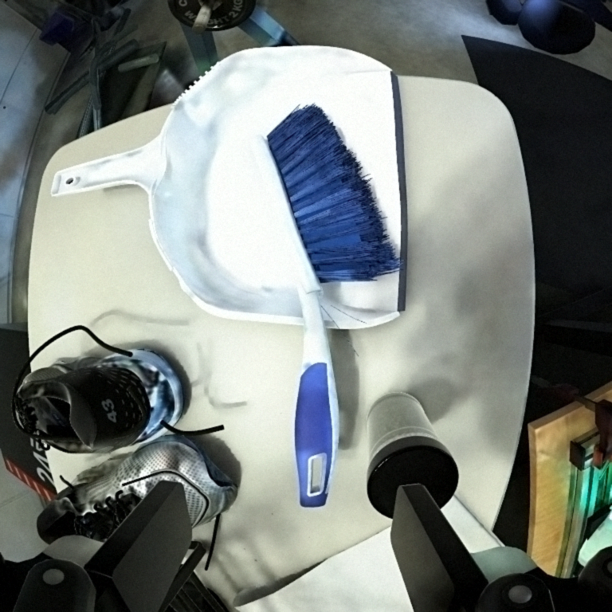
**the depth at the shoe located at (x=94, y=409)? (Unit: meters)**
It's 0.172 meters away.

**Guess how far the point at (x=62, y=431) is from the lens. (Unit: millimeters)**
It's roughly 223 millimeters from the lens.

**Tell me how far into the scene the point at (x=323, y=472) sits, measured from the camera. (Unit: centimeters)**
It's about 17.6 centimeters away.

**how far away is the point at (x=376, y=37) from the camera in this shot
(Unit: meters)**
That's 1.063 meters.

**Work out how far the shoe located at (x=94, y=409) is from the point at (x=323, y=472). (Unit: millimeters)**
Roughly 163 millimeters in a straight line.

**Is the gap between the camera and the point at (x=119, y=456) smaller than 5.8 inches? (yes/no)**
no

